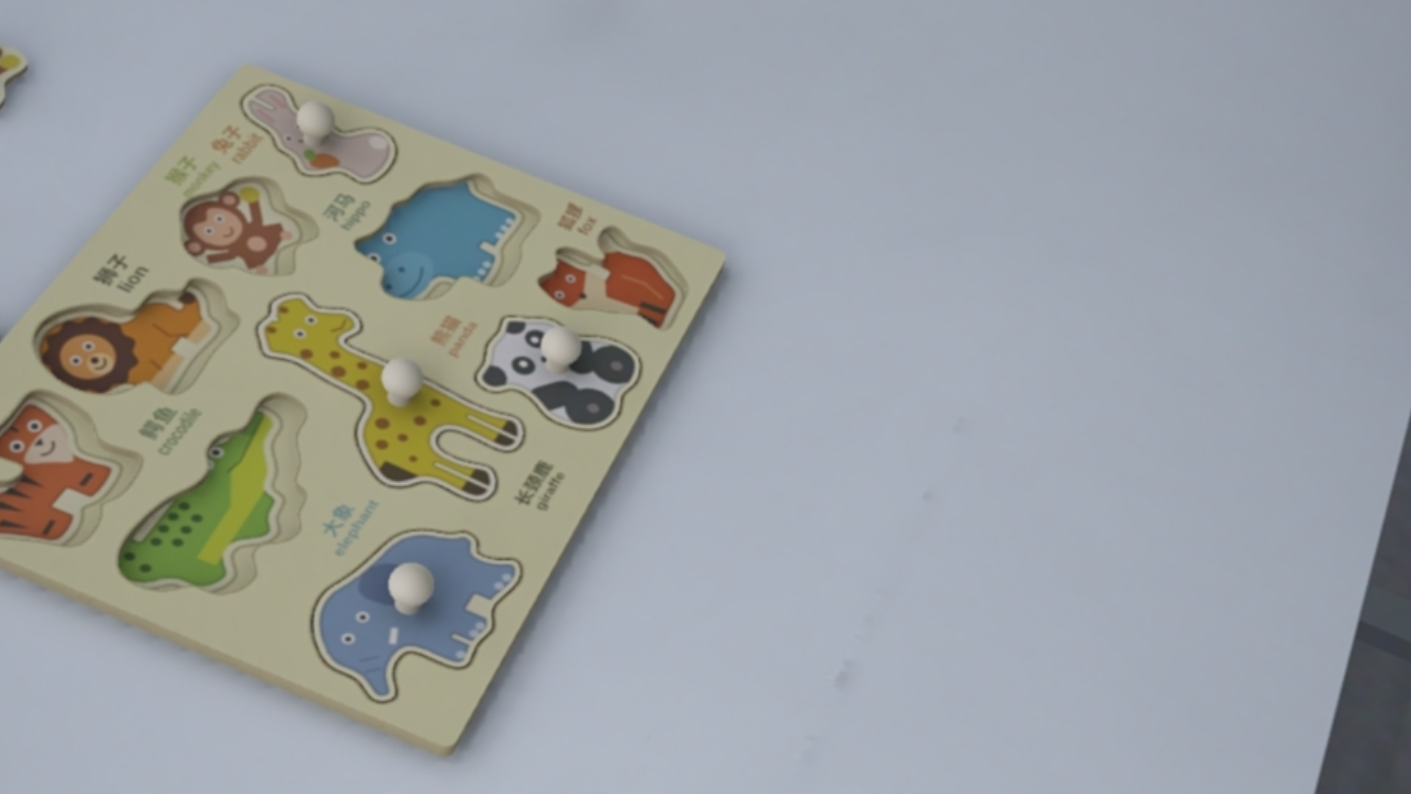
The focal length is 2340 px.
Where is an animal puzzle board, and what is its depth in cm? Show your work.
Location: (90, 489)
Edge pixels: (56, 279), (590, 507)
Size in pixels = √((590 − 56)² + (507 − 279)²) = 581 px
True size ≈ 17.9 cm
Distance = focal length × true size ÷ size in pixels = 2340 × 17.9 ÷ 581 = 72.1 cm
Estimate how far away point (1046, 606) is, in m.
0.708
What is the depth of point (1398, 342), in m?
0.819
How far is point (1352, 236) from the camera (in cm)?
85.4
